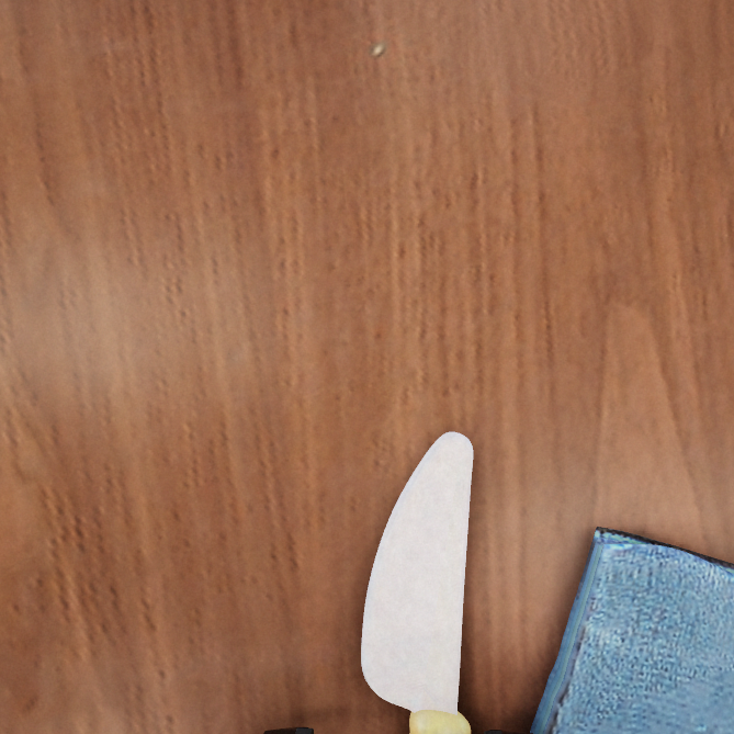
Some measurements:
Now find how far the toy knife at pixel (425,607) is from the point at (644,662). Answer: 5.6 centimetres.
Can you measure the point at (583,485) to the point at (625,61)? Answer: 11.5 centimetres.
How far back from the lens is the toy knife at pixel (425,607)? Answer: 11.8 centimetres.
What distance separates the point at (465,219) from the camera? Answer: 12.7 centimetres.
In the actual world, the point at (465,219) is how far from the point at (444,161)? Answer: 1.7 centimetres.
